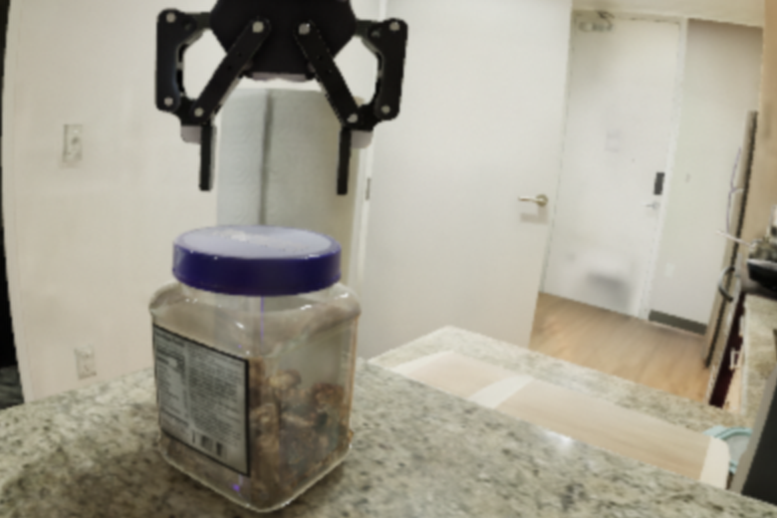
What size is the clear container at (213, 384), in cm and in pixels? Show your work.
True size ~ 14.1 cm
Edges: (156, 394), (353, 398)
Apparent size = sqrt((353 - 156)**2 + (398 - 394)**2) = 197 px
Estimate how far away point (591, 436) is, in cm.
65.2
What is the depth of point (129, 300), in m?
1.76
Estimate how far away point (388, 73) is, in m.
0.29
